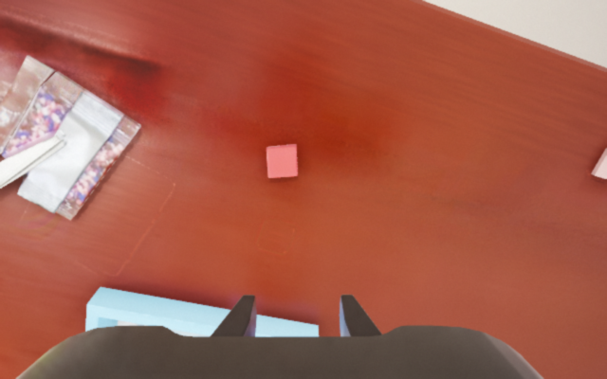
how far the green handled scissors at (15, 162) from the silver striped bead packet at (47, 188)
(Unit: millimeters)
20
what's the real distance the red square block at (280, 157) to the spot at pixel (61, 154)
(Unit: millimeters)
116
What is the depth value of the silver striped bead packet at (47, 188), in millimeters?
233
